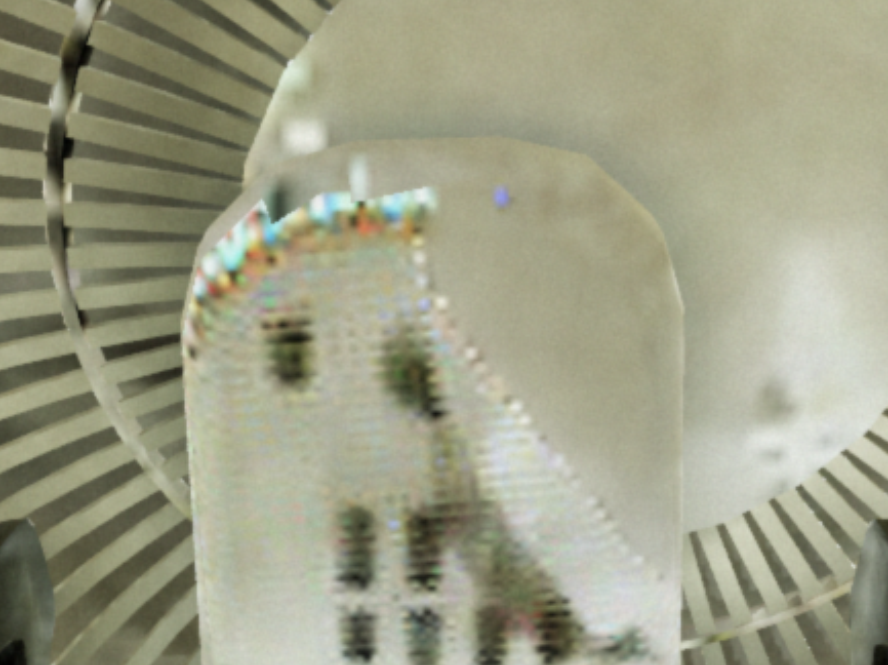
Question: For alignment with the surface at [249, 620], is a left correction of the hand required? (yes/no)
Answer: yes

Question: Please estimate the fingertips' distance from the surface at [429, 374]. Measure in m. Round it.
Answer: Measured from the fingertips, the surface at [429, 374] is 0.02m away.

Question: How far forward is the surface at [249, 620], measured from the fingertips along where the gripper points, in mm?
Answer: Along where the gripper points, the separation between its tips and the surface at [249, 620] is 6mm.

